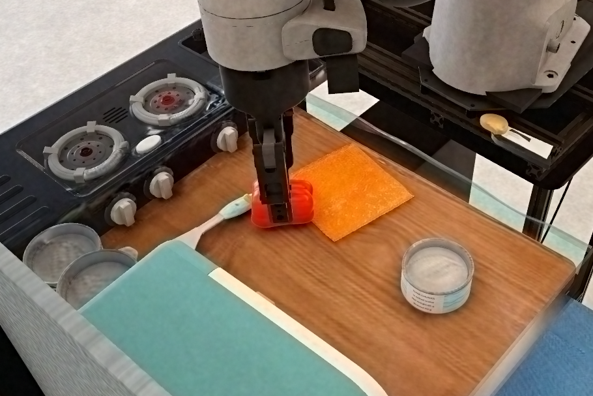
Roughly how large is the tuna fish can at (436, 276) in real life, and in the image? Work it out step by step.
Actual size ≈ 7.2 cm
Endpoints: (435, 314), (439, 238)
Apparent size = √((439 - 435)² + (314 - 238)²) = 76 px
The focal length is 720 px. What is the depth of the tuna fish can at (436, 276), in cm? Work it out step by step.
Depth = focal length × actual size / apparent size = 720 × 7.2 / 76 = 68.2 cm
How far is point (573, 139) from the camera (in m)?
0.843
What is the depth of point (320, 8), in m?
0.565
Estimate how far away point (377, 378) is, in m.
0.611
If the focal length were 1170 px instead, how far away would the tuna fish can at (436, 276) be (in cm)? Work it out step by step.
Depth = focal length × actual size / apparent size = 1170 × 7.2 / 76 = 110.8 cm
